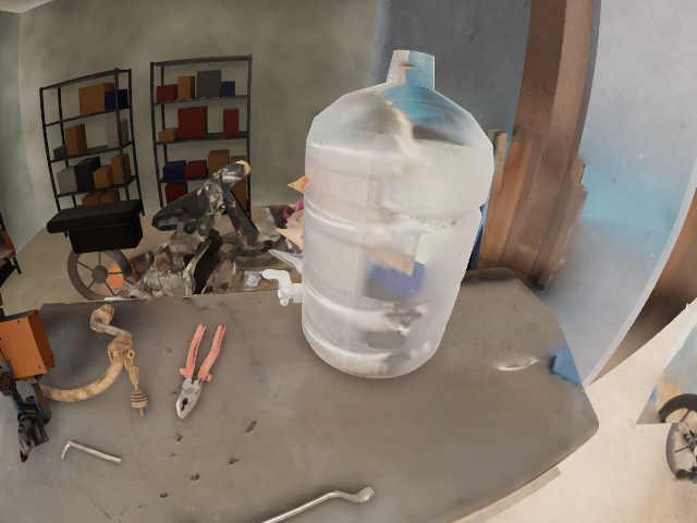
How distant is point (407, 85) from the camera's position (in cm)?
35.6

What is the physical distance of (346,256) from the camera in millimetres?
393

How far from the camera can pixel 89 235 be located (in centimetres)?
157.5

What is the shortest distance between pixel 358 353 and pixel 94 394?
46.0 centimetres

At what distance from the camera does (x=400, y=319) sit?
1.401 feet

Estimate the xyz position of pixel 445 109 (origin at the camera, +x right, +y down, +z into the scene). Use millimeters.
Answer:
(114, -178, 329)

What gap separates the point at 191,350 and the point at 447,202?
0.484 meters

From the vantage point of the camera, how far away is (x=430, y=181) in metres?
0.324

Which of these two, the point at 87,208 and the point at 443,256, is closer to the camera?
the point at 443,256

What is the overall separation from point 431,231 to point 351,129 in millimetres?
149

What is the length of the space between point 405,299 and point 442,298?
0.076m

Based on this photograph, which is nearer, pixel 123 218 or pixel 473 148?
pixel 473 148

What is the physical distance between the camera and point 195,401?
1.404 feet

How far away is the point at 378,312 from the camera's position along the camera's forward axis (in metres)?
0.425

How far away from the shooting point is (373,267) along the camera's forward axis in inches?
15.21

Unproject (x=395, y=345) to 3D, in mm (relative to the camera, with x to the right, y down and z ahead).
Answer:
(70, 125, 456)

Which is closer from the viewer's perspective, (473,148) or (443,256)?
(473,148)
